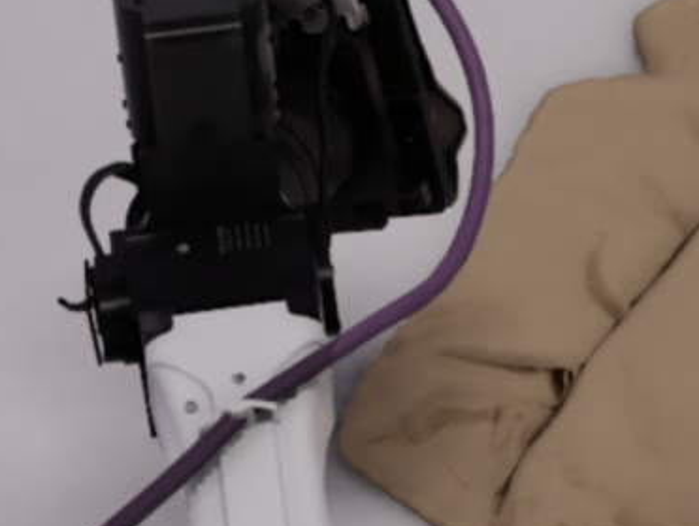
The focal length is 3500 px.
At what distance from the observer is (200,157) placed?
4.214ft

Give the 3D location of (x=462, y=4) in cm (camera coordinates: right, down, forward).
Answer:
(5.5, -12.7, 171.7)

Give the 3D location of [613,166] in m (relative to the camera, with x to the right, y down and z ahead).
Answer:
(0.125, -0.045, 1.651)

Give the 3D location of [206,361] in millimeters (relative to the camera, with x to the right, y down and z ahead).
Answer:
(-49, 34, 1211)

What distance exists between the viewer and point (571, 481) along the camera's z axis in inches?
62.18

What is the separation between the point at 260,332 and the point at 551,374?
1.347 feet

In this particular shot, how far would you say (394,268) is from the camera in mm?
1659

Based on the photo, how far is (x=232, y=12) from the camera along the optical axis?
1270 mm

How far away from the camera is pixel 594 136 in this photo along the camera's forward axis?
1.657 metres

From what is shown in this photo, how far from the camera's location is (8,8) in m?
1.724

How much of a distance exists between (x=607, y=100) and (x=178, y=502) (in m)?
0.280

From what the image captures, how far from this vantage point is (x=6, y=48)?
1.714 metres

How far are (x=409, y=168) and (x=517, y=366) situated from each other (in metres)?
0.218

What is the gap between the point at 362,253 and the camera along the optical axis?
1.663 meters

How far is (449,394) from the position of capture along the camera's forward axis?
5.283 ft
